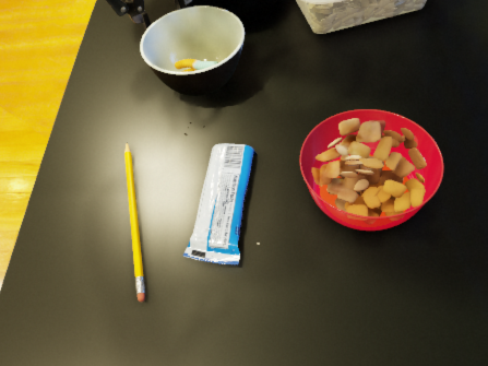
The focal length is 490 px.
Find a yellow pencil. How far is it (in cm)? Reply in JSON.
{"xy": [135, 256], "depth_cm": 44.5}
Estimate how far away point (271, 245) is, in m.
0.442
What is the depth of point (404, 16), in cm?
60.7
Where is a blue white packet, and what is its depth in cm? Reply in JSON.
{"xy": [215, 226], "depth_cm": 44.5}
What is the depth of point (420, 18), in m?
0.602
